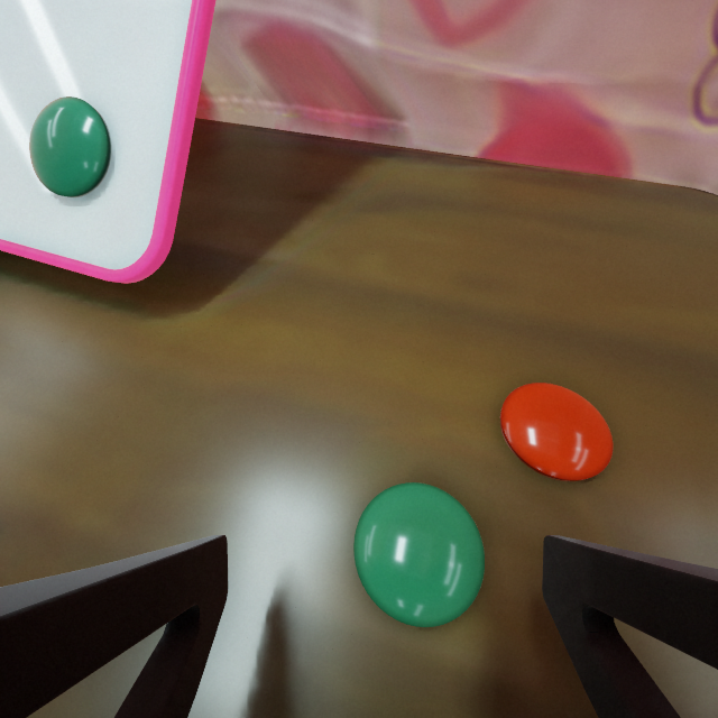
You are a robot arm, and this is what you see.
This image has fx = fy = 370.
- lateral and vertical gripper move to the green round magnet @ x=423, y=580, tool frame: right by 1.2 cm, down by 1.7 cm
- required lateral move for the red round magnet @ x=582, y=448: right
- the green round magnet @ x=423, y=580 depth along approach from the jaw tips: 2.0 cm
